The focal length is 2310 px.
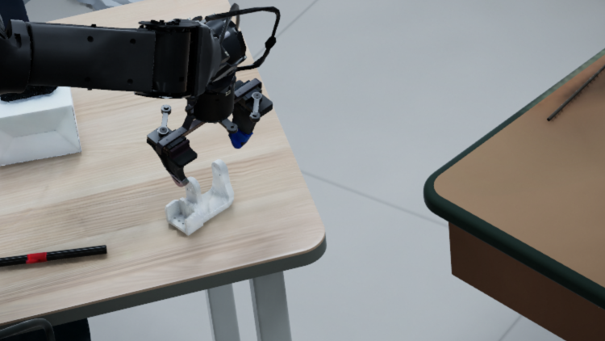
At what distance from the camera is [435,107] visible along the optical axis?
4207 mm

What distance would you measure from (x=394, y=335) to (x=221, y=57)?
121.7 centimetres

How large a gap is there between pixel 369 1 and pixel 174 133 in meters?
1.754

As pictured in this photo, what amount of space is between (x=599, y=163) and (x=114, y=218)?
615 mm

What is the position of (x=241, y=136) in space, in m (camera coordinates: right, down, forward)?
(-0.076, -0.043, 2.876)

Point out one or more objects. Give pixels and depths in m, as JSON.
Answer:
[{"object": "thin dark rod", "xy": [548, 119], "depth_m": 2.978}, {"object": "white box", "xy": [25, 119], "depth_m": 2.982}]

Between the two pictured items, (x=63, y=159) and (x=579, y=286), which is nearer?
(x=579, y=286)

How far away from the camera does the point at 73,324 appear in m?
3.222

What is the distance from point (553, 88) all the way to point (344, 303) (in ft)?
2.929

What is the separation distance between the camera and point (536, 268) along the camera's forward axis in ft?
9.141

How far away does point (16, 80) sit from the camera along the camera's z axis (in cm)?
241.7

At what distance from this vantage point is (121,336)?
380.8 cm

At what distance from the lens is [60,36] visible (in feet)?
7.990

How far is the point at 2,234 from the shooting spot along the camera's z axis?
9.562 feet

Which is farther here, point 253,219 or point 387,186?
point 387,186

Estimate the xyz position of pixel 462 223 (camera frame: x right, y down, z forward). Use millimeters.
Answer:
(198, 65, 2854)

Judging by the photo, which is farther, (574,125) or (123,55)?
(574,125)

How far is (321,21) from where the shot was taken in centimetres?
444.4
